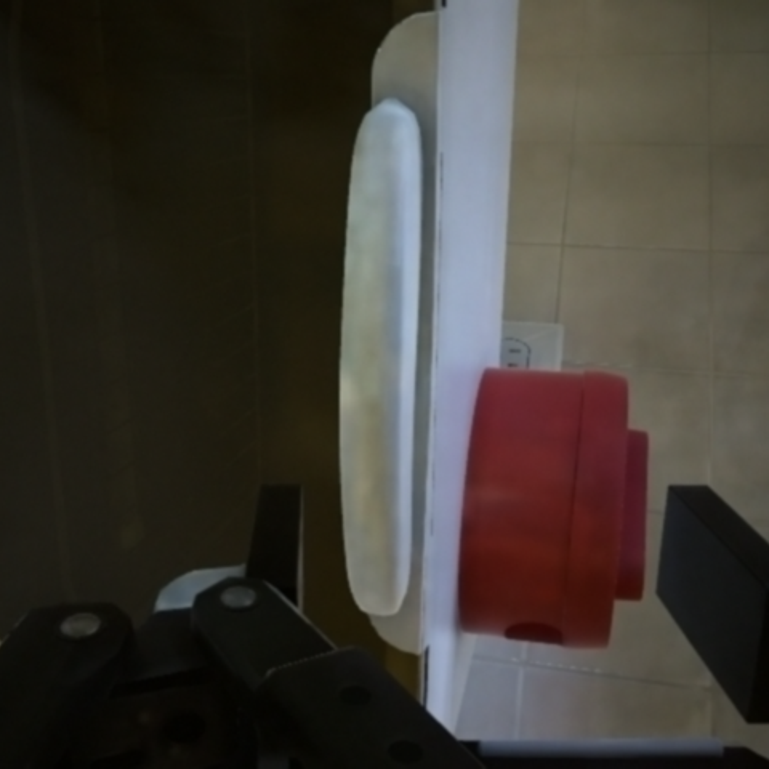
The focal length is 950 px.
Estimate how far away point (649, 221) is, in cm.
75.3
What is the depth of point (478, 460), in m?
0.373
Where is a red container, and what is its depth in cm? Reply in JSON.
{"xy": [564, 441], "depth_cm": 36.9}
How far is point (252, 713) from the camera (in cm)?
10.1
